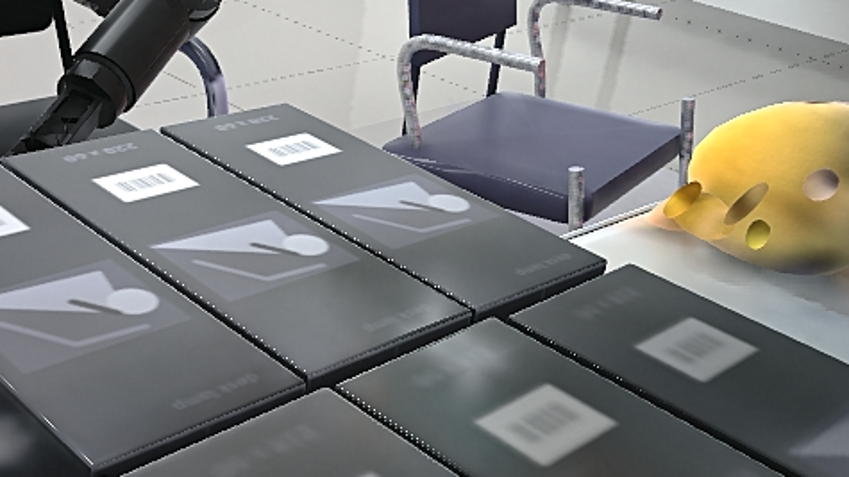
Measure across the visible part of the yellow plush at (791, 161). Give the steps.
Actual size ≈ 12.2 cm
Edge pixels: (778, 271), (799, 102)
Size in pixels = √((799 − 778)² + (271 − 102)²) = 170 px
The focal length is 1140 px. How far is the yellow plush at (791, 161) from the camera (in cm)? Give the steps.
Depth = focal length × actual size ÷ size in pixels = 1140 × 12.2 ÷ 170 = 81.8 cm
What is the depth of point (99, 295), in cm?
36.6
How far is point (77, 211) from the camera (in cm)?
42.0
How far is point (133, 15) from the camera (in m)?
0.983
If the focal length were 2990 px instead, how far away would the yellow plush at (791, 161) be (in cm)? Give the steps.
Depth = focal length × actual size ÷ size in pixels = 2990 × 12.2 ÷ 170 = 214.6 cm
